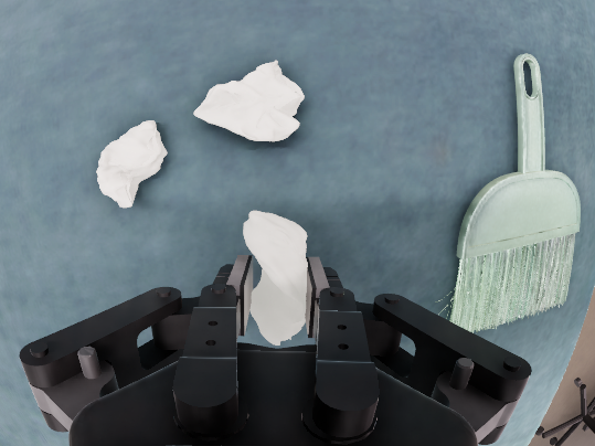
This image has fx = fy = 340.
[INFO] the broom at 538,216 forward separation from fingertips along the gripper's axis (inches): 1.6
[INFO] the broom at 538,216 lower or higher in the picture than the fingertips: higher
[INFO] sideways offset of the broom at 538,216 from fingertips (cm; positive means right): +17.9
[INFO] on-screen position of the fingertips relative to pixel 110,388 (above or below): above
